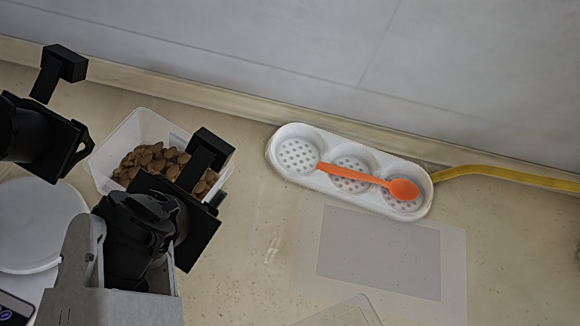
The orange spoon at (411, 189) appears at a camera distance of 90.2cm.
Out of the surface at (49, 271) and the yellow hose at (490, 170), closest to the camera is the surface at (49, 271).
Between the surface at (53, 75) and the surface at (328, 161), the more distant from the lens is the surface at (328, 161).
